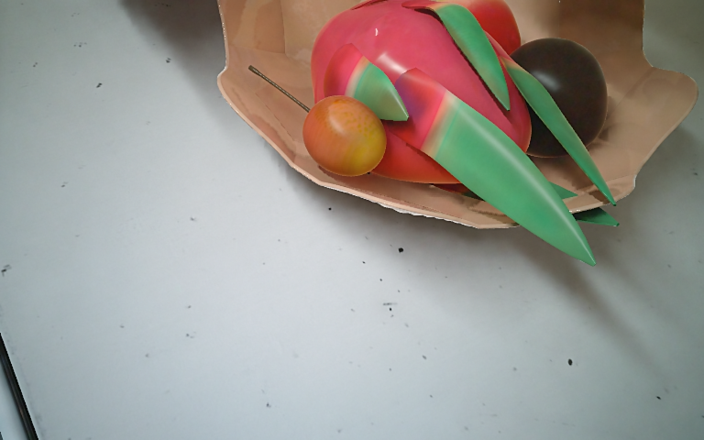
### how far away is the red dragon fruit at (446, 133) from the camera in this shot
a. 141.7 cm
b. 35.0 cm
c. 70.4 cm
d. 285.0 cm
b

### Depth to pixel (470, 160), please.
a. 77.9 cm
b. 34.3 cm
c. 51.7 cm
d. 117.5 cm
b

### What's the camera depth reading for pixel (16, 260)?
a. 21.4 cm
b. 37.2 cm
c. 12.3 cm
b

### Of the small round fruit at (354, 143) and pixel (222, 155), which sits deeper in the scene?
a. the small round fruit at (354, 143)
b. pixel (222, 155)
b

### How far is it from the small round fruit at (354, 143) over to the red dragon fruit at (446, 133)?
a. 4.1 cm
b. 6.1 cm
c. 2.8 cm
a

